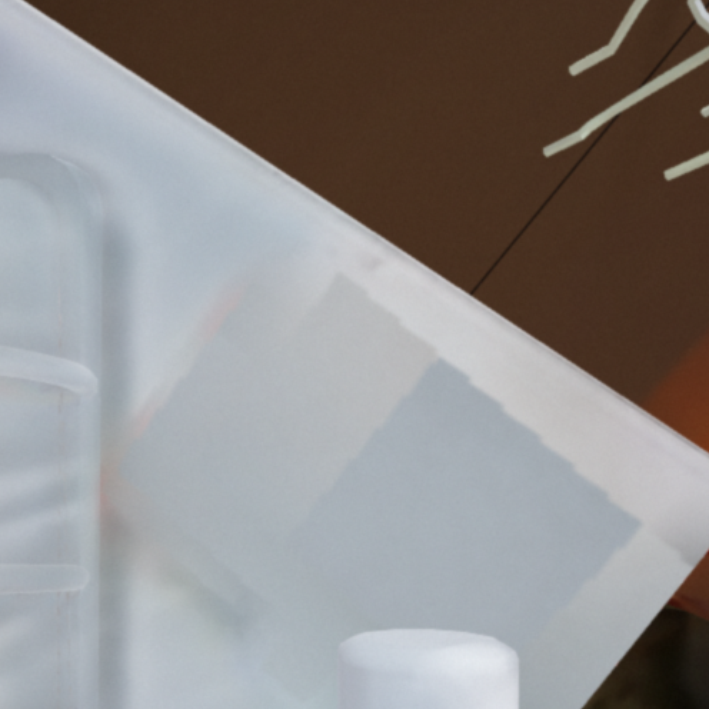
Operator: the depth at the spot at pixel 46,533, in centimeters? Roughly is fine. Digits only.
Robot: 18
Operator: Quick one: depth of the spot at pixel 706,688, in centimeters? Roughly is fine. Digits only.
Robot: 37
Operator: how far the spot at pixel 706,688 from the spot at pixel 83,173
Measure in centimeters. Roughly is fine. Digits only.
Robot: 41
Operator: In terms of distance to the camera, which is greater: the spot at pixel 99,356 or the spot at pixel 681,682?
Robot: spot at pixel 681,682
Operator: Does the spot at pixel 83,173 sit beyond the 8 cm mark from the camera?
Robot: Yes
Operator: Say the depth of the spot at pixel 373,662. Measure in centimeters. Roughly is fine. Digits only.
Robot: 7
